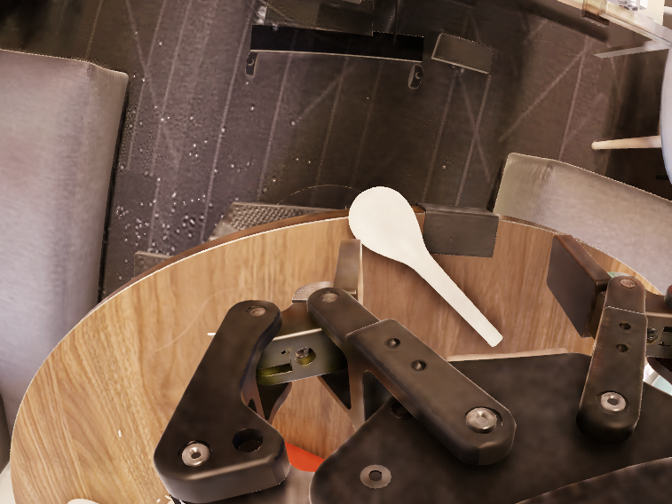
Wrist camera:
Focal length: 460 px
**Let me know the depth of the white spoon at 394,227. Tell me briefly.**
Around 275 millimeters.

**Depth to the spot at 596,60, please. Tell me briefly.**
The depth is 1277 millimeters.

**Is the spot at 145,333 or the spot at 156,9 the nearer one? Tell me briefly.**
The spot at 145,333, by the look of it.

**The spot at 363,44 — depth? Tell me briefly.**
About 1124 millimeters.

